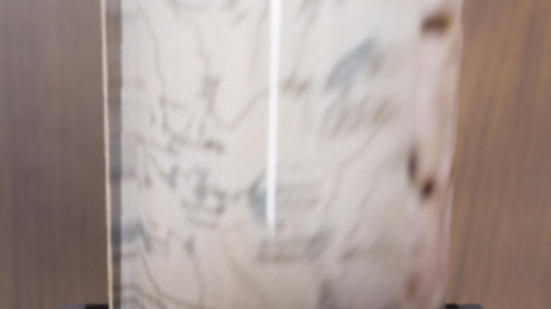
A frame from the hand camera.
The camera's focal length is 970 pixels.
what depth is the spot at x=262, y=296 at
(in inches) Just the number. 6.3
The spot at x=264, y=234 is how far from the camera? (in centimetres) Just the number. 15.7
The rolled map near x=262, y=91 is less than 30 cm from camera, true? yep
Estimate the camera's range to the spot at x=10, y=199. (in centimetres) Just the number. 31.5
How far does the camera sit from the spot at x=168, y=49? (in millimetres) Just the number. 154
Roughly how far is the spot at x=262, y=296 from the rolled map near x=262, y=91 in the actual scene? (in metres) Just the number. 0.034
